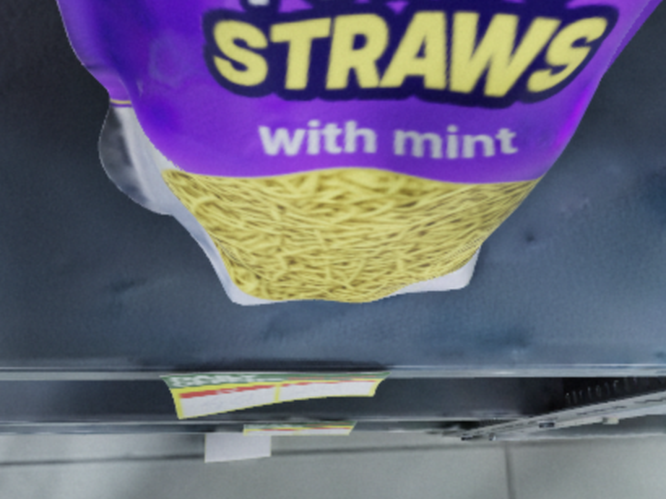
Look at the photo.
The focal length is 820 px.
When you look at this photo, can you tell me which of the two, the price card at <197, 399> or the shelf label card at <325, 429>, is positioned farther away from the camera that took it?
the shelf label card
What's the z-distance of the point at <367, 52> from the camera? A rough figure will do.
19 cm
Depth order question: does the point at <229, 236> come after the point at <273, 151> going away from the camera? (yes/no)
yes
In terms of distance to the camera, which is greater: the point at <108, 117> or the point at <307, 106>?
the point at <108, 117>
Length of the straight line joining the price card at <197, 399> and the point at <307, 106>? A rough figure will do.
21 cm
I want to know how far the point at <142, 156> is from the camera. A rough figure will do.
27 cm
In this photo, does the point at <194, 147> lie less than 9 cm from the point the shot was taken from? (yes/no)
no
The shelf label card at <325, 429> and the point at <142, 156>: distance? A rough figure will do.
53 cm
